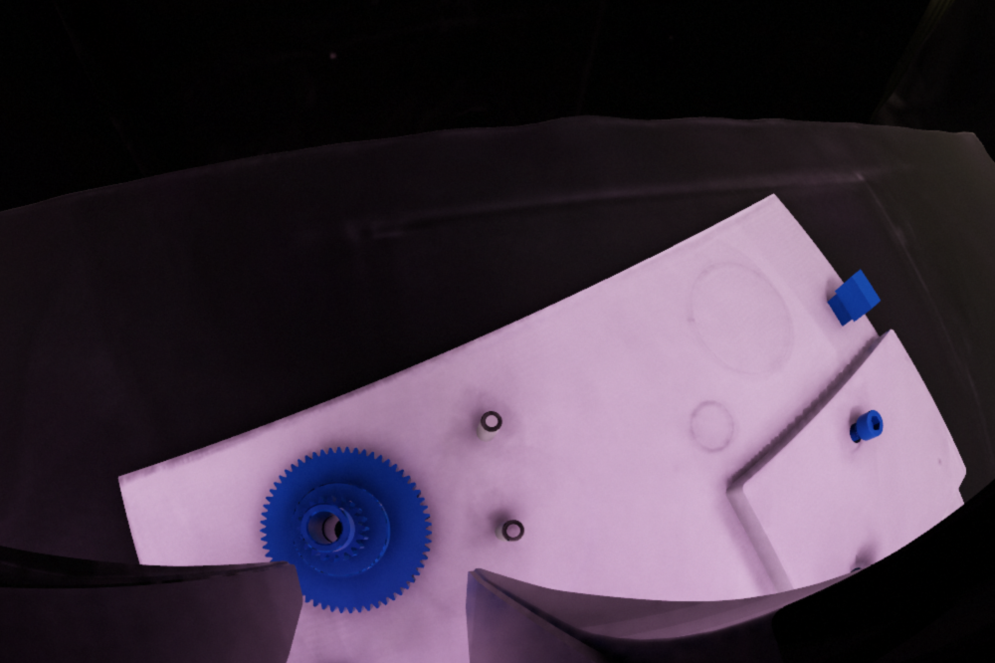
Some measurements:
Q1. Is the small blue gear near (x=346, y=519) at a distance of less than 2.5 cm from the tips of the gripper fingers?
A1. No

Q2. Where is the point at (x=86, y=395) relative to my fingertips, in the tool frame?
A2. Left: 15.8 cm; down: 2.5 cm; forward: 11.0 cm

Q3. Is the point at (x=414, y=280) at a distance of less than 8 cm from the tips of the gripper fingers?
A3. No

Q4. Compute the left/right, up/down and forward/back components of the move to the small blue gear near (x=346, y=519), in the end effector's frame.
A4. Left: 1.5 cm; down: 2.3 cm; forward: 4.7 cm

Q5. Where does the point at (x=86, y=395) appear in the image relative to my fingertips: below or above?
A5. Above

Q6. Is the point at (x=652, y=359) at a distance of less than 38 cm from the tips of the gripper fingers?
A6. Yes

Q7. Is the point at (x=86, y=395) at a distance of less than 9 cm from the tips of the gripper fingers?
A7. No

